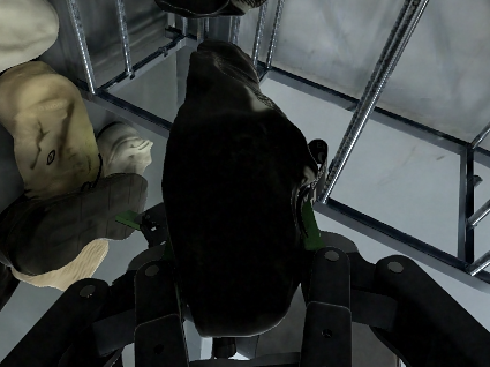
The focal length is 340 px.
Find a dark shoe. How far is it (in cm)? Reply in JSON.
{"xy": [37, 230], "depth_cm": 37.6}
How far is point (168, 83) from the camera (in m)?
0.672
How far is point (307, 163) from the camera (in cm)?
13.8
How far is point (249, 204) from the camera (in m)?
0.110
